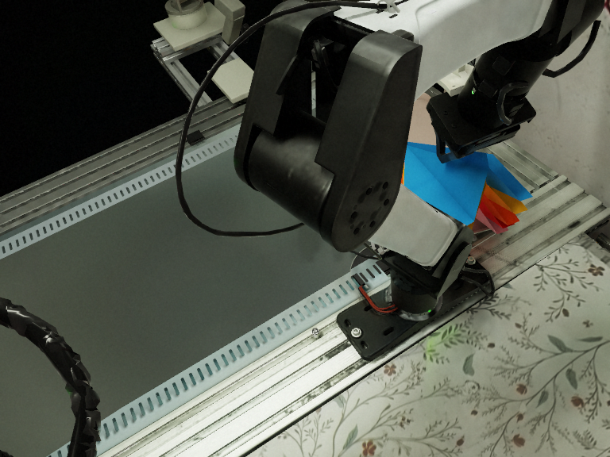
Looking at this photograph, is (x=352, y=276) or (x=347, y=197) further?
(x=352, y=276)

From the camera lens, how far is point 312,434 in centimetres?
53.0

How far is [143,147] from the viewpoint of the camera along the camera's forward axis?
0.874 metres

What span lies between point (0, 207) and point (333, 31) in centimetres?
77.0

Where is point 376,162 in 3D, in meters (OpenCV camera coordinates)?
(0.039, -0.037, 0.264)

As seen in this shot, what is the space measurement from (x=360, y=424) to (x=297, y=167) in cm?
36.4

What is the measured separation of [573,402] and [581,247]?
8.47 inches

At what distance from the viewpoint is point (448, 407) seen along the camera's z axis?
1.743 feet

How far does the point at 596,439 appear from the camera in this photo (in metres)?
0.495

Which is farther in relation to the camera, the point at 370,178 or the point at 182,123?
the point at 182,123

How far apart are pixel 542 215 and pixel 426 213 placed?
1.121 ft

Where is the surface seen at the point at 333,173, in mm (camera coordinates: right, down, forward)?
(16, -30, 259)

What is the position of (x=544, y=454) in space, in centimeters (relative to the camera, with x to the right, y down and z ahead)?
(24.7, 23.3, 49.2)

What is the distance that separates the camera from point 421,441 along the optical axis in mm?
513

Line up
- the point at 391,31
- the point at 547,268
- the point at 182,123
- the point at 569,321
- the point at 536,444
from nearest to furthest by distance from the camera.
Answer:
the point at 391,31 → the point at 536,444 → the point at 569,321 → the point at 547,268 → the point at 182,123

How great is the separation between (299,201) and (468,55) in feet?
0.509

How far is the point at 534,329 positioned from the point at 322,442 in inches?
11.27

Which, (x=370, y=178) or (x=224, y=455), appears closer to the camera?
(x=370, y=178)

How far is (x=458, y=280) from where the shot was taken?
61.3 centimetres

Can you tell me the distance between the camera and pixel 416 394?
0.544 meters

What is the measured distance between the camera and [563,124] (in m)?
0.675

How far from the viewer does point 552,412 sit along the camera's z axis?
1.691 feet

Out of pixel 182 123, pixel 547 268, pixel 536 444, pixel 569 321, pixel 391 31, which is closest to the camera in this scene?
pixel 391 31
